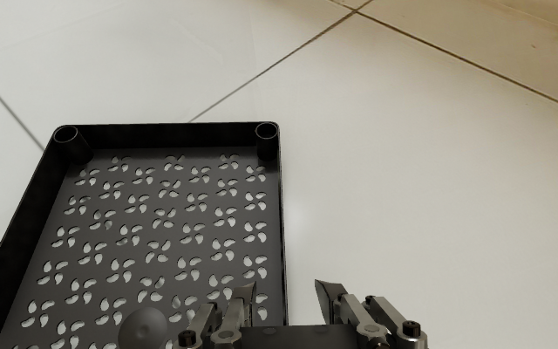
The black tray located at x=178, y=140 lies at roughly 34.3 cm from the camera.
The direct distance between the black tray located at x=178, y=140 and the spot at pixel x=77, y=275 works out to 15.0 cm.
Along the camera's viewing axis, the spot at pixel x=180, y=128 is 32.8 cm out.
